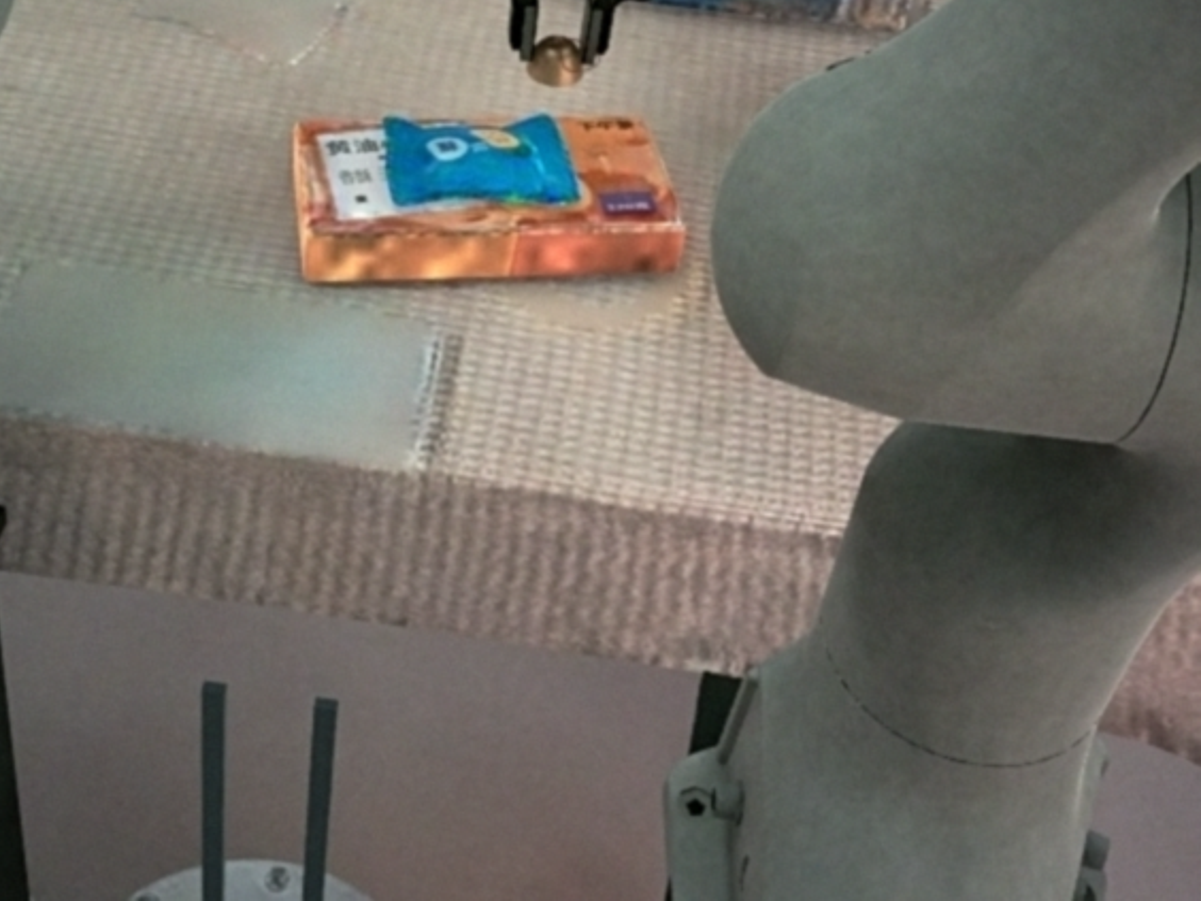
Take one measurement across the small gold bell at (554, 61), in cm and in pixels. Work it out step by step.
Real size ~ 2.9 cm
Edges: (528, 61), (581, 61)
Size in pixels = 581 - 528 = 53 px
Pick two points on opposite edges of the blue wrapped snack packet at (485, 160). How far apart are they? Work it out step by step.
Real size ~ 10.3 cm
Edges: (385, 163), (570, 158)
Size in pixels = sqrt((570 - 385)**2 + (163 - 158)**2) = 185 px
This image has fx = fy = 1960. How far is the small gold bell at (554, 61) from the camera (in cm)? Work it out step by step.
Depth = focal length * real size / size in pixels = 1960 * 2.9 / 53 = 107.2 cm
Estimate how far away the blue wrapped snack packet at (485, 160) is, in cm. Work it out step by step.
Depth = focal length * real size / size in pixels = 1960 * 10.3 / 185 = 109.1 cm
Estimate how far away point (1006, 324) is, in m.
0.558
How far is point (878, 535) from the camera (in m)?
0.680
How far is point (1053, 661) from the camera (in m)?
0.658
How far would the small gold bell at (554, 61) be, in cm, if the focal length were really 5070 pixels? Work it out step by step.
Depth = focal length * real size / size in pixels = 5070 * 2.9 / 53 = 277.4 cm
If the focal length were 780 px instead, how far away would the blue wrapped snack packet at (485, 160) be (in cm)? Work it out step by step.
Depth = focal length * real size / size in pixels = 780 * 10.3 / 185 = 43.4 cm
